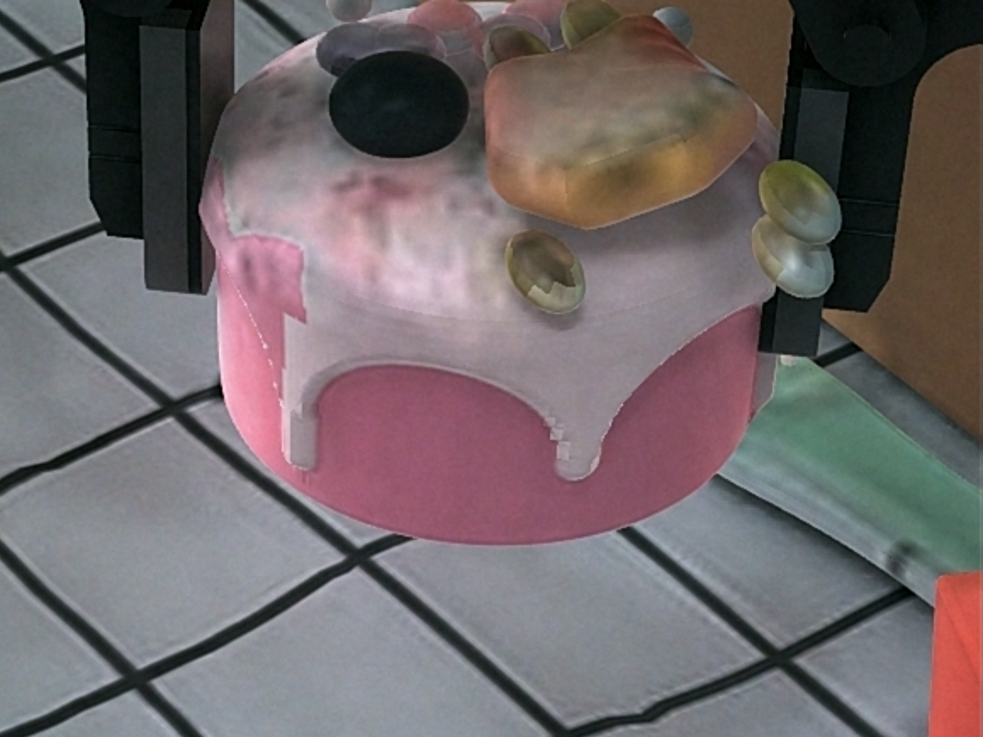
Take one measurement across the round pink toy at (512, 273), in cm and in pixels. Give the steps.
Real span ≈ 6.9 cm
Edges: (215, 273), (833, 273)
Apparent span = 833 - 215 = 618 px
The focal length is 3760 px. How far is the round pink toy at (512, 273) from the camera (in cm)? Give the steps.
Depth = focal length * real span / apparent span = 3760 * 6.9 / 618 = 42.0 cm
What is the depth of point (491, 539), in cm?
41.4
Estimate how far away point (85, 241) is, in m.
0.61
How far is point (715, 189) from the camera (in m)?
0.41
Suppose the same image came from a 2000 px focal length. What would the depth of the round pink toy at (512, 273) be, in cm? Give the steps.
Depth = focal length * real span / apparent span = 2000 * 6.9 / 618 = 22.3 cm
